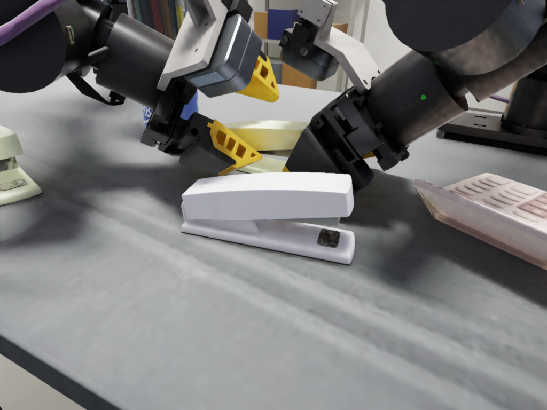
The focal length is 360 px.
**Question:** Camera distance of the pink calculator at pixel (500,206)?
**Answer:** Roughly 0.260 m from the viewpoint.

**Question:** Which is the more faraway one, the point at (459,381) or the white stapler at pixel (228,217)?
**Answer:** Probably the white stapler at pixel (228,217).

**Question:** Let me know the depth of the point at (287,280).
**Answer:** It's roughly 0.217 m from the lens.

**Question:** Does the gap between the lens and the point at (461,236) exceed 0.4 m?
**Answer:** no

**Question:** The point at (501,143) is further than the point at (512,55) by how much?
**Answer:** 0.239 m behind.

**Question:** How far from the camera would you say the point at (204,124) is?
**Answer:** 0.273 m.

